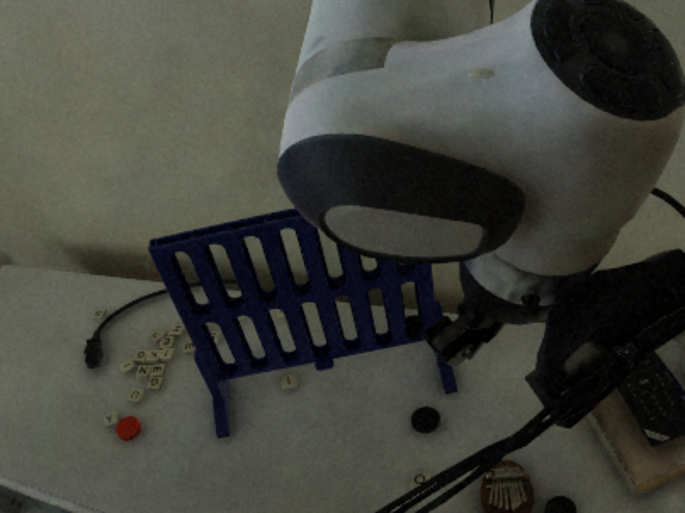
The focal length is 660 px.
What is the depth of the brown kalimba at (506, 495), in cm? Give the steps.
True size ≈ 5.3 cm
Endpoints: (479, 495), (533, 495)
Apparent size = 533 - 479 = 54 px
Depth = focal length × true size / apparent size = 660 × 5.3 / 54 = 64.8 cm
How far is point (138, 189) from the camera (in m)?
0.888
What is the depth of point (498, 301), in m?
0.400
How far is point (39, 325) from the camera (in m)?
0.869
